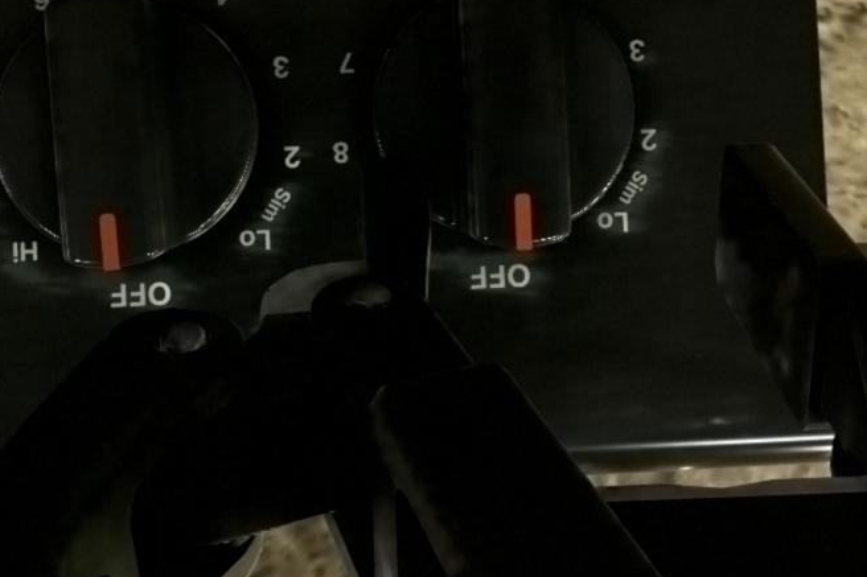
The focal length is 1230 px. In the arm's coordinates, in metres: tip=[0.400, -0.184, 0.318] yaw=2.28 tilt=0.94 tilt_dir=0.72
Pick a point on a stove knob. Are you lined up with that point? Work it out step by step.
Stove knob: at (75, 114)
Going straight down, the gripper lands: above the picture
Error right in the picture ≈ -0.077 m
Error up in the picture ≈ -0.033 m
Picture right, in the arm's axes = (cos(yaw), sin(yaw)) = (cos(2.28), sin(2.28)) = (-0.651, 0.759)
Picture up, in the arm's axes = (-sin(yaw), cos(yaw)) = (-0.759, -0.651)
Move = error right × picture right + error up × picture up = -0.077 × (-0.651, 0.759) + (-0.033) × (-0.759, -0.651) = (0.075, -0.037) m
New position = tip + move = (0.400, -0.184) + (0.075, -0.037) = (0.475, -0.221) m
Distance to move = √(0.075² + (-0.037)²) = 0.084 m
Lined up (within 0.02 m)? 0.084 ≥ 0.02, so no
